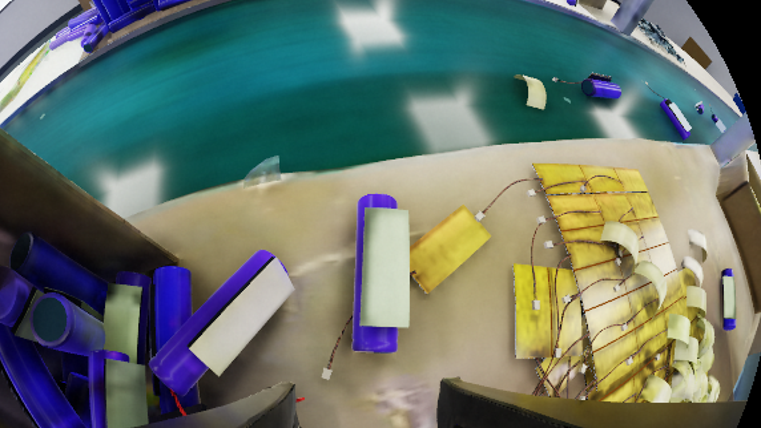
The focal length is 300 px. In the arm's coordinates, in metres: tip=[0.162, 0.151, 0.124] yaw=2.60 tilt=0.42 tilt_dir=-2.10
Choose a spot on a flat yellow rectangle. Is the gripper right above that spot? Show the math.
Flat yellow rectangle: pixel (450, 249)
Where the gripper would land: (357, 381)
Offset right in the picture ≈ 0.046 m
Offset up in the picture ≈ 0.060 m
Picture right, in the arm's axes = (cos(yaw), sin(yaw)) = (cos(2.60), sin(2.60)) = (-0.857, 0.516)
Picture up, in the arm's axes = (-sin(yaw), cos(yaw)) = (-0.516, -0.857)
Move = offset right × picture right + offset up × picture up = 0.046 × (-0.857, 0.516) + 0.060 × (-0.516, -0.857) = (-0.070, -0.028) m
Target = tip + move = (0.162, 0.151) + (-0.070, -0.028) = (0.092, 0.123) m
Distance to move = √((-0.070)² + (-0.028)²) = 0.075 m
Lined up (within 0.02 m)? 0.075 ≥ 0.02, so no
